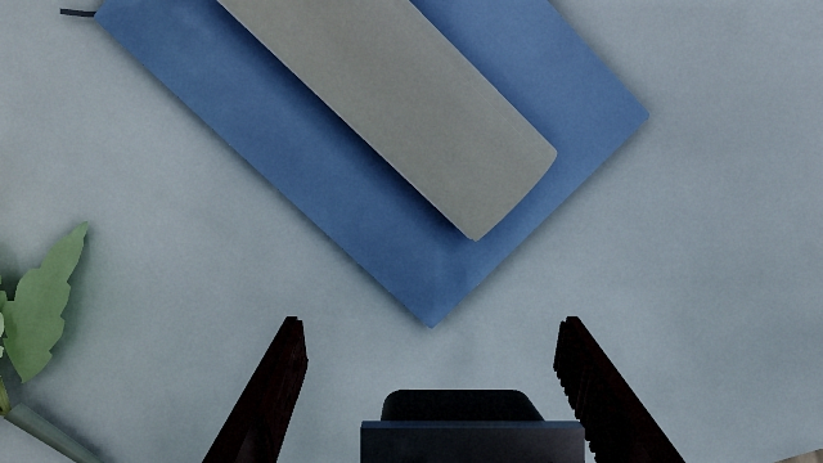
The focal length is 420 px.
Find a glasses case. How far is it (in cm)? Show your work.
Pixel: (477, 181)
Opposite edges: (347, 123), (437, 28)
Apparent size = √((437 − 347)² + (123 − 28)²) = 131 px
Physical size ≈ 5.3 cm
Distance = focal length × physical size ÷ apparent size = 420 × 5.3 ÷ 131 = 17.0 cm
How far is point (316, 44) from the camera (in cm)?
16.1
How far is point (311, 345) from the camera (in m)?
0.225
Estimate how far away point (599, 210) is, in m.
0.213
